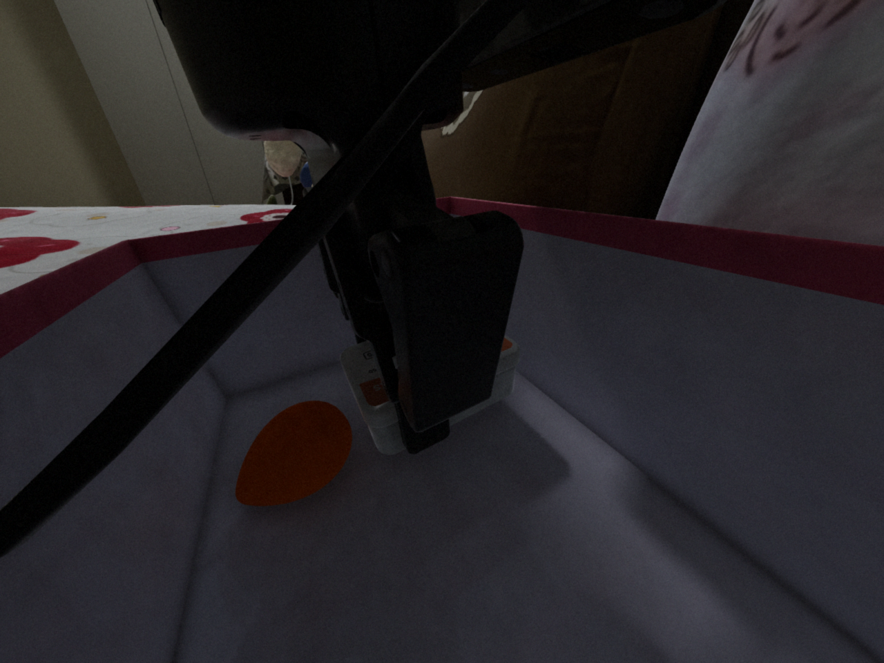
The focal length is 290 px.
> Give me the width of the orange makeup sponge, please.
Roughly 3.7 cm
> Depth estimate for the orange makeup sponge, please.
Roughly 11.9 cm
